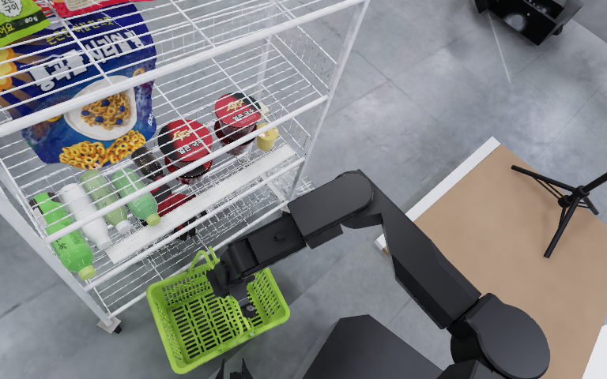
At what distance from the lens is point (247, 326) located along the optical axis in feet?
3.152

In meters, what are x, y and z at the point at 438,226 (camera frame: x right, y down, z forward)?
(0.558, 0.152, 1.606)

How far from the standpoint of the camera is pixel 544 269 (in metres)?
1.610

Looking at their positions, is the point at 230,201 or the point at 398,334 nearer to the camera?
the point at 230,201

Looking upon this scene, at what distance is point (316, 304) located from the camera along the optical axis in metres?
1.350

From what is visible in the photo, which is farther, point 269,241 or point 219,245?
point 219,245

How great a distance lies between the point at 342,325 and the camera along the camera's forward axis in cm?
108.3

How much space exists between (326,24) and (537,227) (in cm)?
149.1

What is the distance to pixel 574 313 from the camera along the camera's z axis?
5.030ft

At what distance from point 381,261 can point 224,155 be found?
753 millimetres

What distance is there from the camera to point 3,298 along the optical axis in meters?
1.153

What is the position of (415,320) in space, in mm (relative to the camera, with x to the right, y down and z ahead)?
(403, 472, 1399)

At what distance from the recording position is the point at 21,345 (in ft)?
3.621

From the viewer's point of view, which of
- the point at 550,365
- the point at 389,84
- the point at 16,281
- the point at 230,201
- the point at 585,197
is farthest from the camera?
the point at 389,84

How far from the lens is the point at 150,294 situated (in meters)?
1.075

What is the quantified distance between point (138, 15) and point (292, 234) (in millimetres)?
483

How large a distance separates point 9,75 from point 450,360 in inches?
56.63
